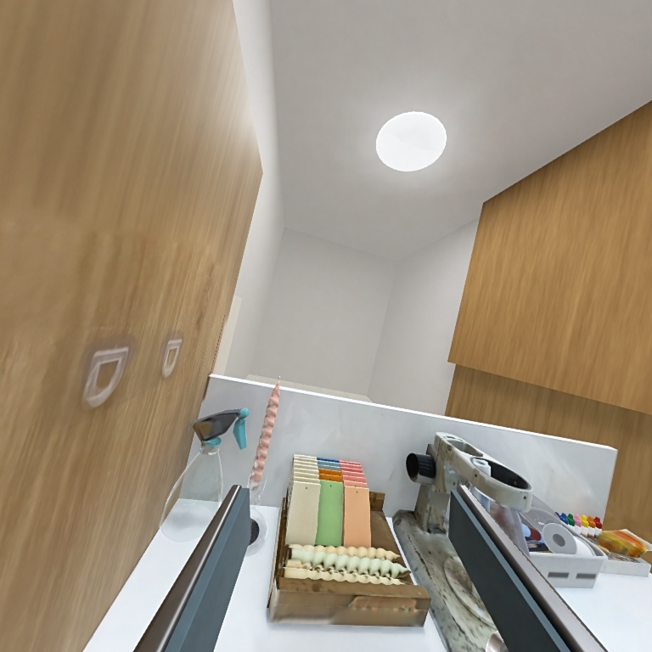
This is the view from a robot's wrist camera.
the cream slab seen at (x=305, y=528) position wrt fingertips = Left: 4.4 cm, down: 28.8 cm, forward: 25.8 cm.
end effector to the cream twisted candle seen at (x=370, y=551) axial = 25.1 cm.
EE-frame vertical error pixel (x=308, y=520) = Down: 28.1 cm.
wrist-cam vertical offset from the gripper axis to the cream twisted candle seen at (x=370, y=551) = Down: 32.2 cm.
